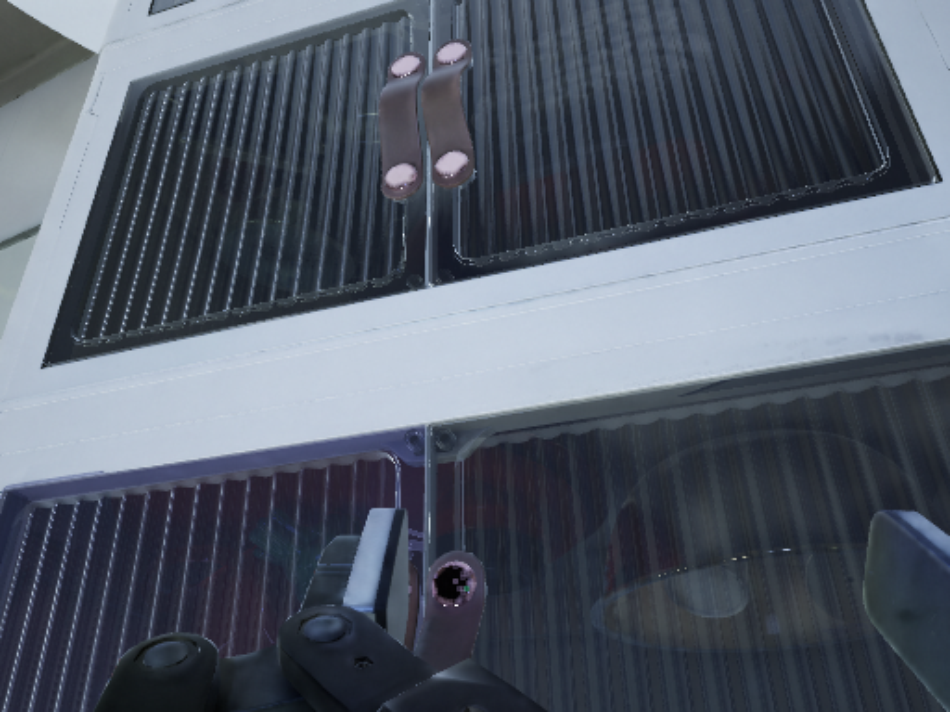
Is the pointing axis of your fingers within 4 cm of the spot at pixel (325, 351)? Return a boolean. false
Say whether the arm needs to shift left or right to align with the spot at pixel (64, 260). left
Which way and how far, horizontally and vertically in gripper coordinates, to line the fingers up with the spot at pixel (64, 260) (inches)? 9.4 in left, 0.9 in up
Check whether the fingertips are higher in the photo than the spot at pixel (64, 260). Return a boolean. false
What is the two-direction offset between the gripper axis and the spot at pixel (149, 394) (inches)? 6.6 in left, 1.0 in down
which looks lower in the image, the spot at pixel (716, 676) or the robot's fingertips the spot at pixel (716, 676)
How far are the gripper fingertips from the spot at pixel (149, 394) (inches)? 10.2 in
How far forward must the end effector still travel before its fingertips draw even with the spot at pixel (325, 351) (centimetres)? 18.0 cm
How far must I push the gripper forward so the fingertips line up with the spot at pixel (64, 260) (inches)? 11.0 in
